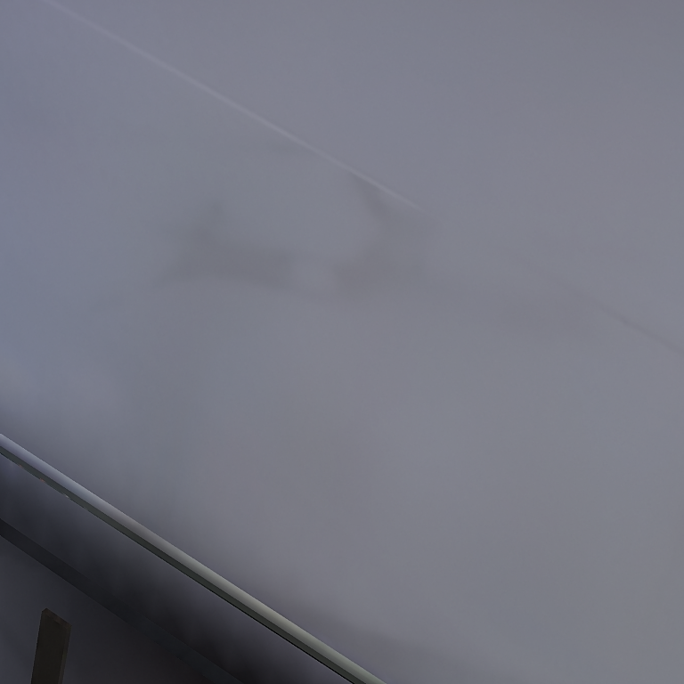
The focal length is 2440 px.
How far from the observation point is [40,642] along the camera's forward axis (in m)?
1.332

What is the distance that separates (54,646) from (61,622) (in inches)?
0.72

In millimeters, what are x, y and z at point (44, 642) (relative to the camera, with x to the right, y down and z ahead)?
(-162, 164, 1330)

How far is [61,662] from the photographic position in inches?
52.31

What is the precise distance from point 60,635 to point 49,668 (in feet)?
0.095

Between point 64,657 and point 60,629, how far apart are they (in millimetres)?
21

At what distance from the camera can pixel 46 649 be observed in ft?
4.368

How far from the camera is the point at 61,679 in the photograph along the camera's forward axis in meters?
1.340

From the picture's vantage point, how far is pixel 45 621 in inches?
51.99

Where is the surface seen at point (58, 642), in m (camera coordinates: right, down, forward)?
(-0.154, 0.163, 1.322)

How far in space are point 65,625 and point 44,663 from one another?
1.42 inches

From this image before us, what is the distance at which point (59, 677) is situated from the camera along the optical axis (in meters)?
1.336

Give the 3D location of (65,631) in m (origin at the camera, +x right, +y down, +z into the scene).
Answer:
(-0.149, 0.156, 1.314)

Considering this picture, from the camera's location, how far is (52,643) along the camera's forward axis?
1326 mm

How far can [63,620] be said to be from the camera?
1317mm

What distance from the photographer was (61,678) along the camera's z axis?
4.392ft
